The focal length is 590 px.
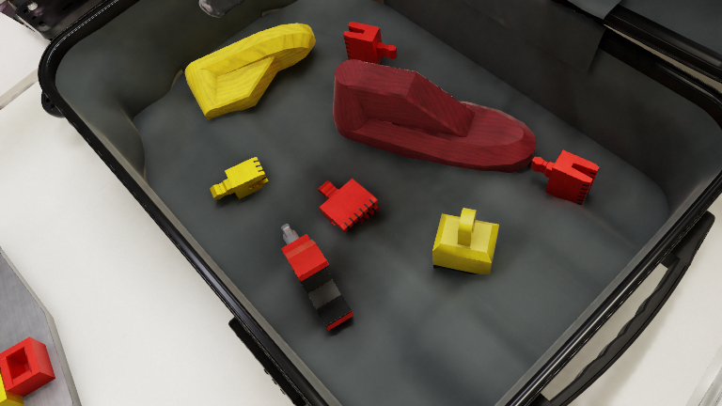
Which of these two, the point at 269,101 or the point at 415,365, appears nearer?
the point at 415,365

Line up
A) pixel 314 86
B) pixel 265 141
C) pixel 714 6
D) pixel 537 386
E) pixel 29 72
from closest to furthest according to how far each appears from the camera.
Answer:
pixel 537 386 < pixel 714 6 < pixel 265 141 < pixel 314 86 < pixel 29 72

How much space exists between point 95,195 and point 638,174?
20.11 inches

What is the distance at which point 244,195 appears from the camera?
55.0cm

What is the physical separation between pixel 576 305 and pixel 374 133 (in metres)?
0.23

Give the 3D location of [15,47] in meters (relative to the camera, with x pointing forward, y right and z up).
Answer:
(0.700, -0.408, 0.184)

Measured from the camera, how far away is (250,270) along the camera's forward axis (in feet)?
1.70

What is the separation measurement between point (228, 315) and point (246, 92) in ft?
0.71

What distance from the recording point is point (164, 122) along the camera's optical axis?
0.59m

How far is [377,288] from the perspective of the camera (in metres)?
0.48

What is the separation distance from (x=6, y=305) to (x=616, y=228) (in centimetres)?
53.1

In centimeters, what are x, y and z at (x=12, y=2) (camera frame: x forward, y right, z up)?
(72.7, -42.7, 24.6)

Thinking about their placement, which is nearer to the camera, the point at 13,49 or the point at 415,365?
the point at 415,365

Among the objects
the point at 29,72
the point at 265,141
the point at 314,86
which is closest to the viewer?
the point at 265,141

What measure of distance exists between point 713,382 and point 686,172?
16.2 cm

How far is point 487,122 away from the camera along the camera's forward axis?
52.5cm

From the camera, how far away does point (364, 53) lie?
0.59m

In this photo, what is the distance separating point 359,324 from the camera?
481 millimetres

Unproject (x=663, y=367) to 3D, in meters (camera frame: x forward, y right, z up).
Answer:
(0.446, 0.228, -0.124)

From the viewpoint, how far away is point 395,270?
19.22 inches

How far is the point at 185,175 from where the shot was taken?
577 millimetres

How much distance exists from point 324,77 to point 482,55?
0.16 m

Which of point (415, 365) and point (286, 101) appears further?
point (286, 101)
